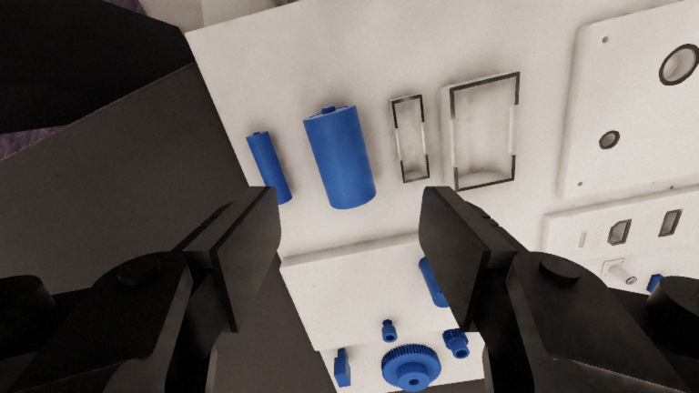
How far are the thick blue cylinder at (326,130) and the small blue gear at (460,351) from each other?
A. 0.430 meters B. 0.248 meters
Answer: B
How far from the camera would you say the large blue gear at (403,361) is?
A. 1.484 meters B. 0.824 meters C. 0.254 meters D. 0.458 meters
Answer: C
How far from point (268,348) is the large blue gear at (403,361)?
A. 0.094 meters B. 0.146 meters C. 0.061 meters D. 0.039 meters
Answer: B
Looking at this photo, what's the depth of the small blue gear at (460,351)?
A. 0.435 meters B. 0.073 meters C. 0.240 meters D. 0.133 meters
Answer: C
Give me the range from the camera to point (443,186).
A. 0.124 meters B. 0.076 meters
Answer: B
